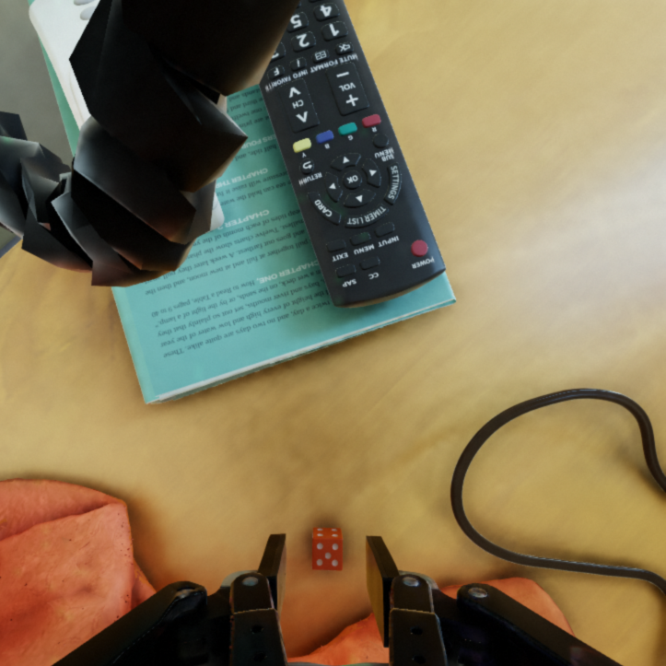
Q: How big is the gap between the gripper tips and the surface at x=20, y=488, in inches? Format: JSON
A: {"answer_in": 6.2}
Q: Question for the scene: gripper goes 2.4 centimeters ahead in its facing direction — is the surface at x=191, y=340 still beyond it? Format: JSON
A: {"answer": false}
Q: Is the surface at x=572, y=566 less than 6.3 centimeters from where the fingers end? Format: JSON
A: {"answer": false}
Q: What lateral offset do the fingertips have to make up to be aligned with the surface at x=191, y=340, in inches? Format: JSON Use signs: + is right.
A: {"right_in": -2.5}
